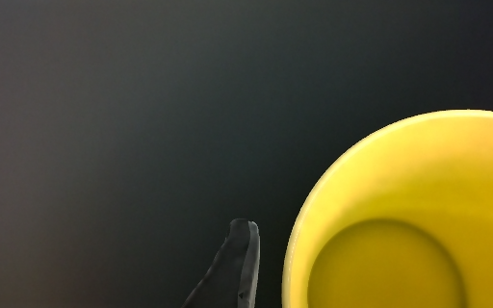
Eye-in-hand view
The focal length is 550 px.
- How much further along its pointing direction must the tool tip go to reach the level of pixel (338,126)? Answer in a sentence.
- The approach depth from the fingertips to pixel (338,126) is about 8.8 centimeters.
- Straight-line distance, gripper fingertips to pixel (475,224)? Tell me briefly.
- Pixel (475,224) sits 4.9 centimeters from the gripper's fingertips.
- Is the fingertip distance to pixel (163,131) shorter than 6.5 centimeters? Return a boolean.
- false
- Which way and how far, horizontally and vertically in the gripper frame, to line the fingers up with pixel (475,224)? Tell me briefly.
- Shift 2.1 centimeters right and 1.6 centimeters down.
